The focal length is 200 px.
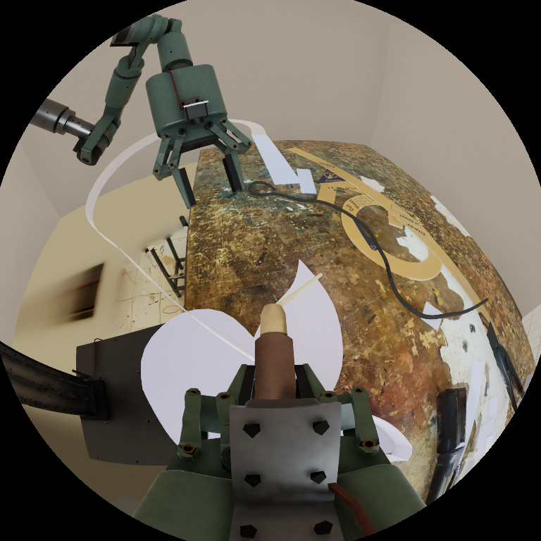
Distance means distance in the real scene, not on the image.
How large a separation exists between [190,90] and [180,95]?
0.57 inches

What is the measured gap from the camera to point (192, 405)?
0.082 meters

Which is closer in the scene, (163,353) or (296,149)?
(163,353)

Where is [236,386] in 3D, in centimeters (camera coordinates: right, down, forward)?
(-2.3, 7.8, 11.3)

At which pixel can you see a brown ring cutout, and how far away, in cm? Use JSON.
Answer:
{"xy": [430, 265], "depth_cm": 37.7}

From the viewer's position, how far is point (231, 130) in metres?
0.199

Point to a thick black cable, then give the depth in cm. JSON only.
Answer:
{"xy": [444, 315], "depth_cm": 29.1}

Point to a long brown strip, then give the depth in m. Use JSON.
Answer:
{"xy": [473, 296], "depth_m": 0.313}

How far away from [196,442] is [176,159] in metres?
0.251

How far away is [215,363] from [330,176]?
65.6cm

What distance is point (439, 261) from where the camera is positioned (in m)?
0.385

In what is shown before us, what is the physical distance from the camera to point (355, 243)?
0.414 metres

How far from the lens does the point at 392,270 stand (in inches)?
14.54

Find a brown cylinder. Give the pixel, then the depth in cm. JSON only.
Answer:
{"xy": [277, 355], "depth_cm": 14.4}

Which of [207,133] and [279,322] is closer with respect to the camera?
[279,322]

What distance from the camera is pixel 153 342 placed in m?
0.278

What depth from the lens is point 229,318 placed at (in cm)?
31.1

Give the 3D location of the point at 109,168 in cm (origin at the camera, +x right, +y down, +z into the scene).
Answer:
(-66.4, -42.3, 52.9)

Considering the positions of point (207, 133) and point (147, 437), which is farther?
point (147, 437)

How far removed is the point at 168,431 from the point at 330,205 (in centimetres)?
59.9

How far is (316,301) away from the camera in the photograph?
1.084 ft

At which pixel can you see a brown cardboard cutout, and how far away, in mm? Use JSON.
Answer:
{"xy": [327, 184], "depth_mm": 571}

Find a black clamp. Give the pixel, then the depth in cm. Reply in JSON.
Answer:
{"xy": [444, 403], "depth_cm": 17.8}
